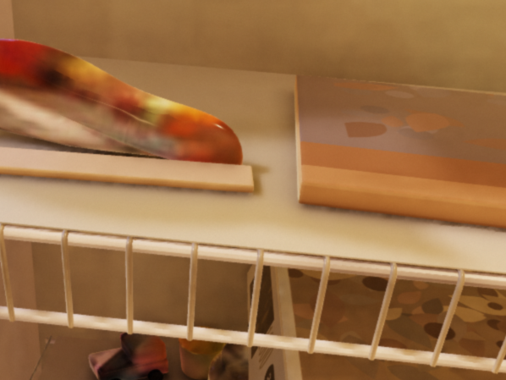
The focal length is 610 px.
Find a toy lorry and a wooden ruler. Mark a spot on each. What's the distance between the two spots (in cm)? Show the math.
Toy lorry: pixel (143, 351), depth ≈ 57.0 cm
Wooden ruler: pixel (244, 181), depth ≈ 27.6 cm
Offset across the image ≈ 13.6 cm
Depth offset = 57.0 - 27.6 = 29.4 cm
Total distance = √(offset across the image² + depth offset²) = √(13.6² + 29.4²) = 32.4 cm
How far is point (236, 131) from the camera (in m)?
0.355
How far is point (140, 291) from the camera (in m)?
0.613
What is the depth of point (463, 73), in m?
0.488
